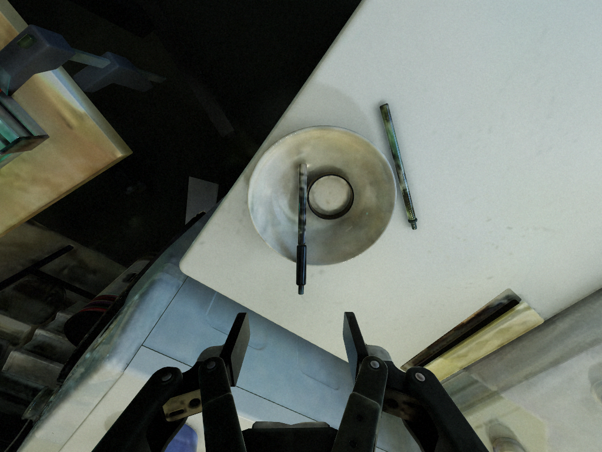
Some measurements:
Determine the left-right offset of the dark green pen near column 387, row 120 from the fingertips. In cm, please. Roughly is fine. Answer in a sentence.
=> With respect to the gripper tips, the lateral displacement of the dark green pen near column 387, row 120 is 9cm to the right.
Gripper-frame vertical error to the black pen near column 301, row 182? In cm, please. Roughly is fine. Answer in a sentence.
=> The up/down move of the end effector in its own frame that lines it up with the black pen near column 301, row 182 is 8cm up.
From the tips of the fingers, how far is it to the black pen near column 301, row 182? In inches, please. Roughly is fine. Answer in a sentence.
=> The black pen near column 301, row 182 is located 5in from the end effector's fingertips.
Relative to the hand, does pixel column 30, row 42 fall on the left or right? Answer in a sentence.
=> Aligning the TCP with pixel column 30, row 42 requires a shift to the left.
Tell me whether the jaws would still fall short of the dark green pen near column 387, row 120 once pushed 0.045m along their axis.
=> Yes
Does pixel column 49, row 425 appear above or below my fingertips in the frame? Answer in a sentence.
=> In the frame, pixel column 49, row 425 is below the fingertips.
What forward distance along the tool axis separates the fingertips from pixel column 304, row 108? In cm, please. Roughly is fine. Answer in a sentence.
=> The gripper's remaining advance to be level with pixel column 304, row 108 is 11cm.
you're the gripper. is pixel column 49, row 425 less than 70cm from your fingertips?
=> Yes
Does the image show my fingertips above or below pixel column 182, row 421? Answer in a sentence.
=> In the image, the fingertips are above pixel column 182, row 421.
